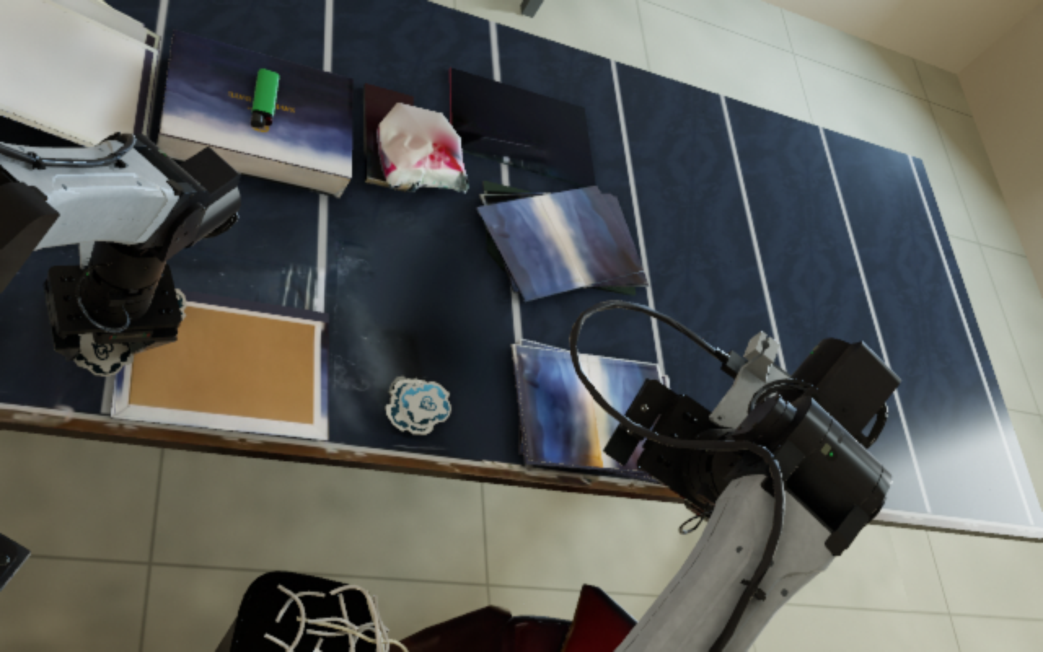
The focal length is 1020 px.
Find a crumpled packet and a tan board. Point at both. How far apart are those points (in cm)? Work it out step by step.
Crumpled packet: at (422, 160), depth: about 123.6 cm
Tan board: at (219, 388), depth: about 103.3 cm
Offset in the image plane: about 32.4 cm
Depth offset = 123.6 - 103.3 = 20.3 cm
Straight-line distance = sqrt(offset in the image plane^2 + depth offset^2) = sqrt(32.4^2 + 20.3^2) = 38.2 cm
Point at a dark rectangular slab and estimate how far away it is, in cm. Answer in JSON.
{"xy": [512, 132], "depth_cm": 140.6}
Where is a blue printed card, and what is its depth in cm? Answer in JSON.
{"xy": [558, 235], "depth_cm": 133.9}
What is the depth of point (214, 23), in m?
1.265
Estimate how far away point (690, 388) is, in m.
1.334
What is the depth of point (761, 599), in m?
0.544
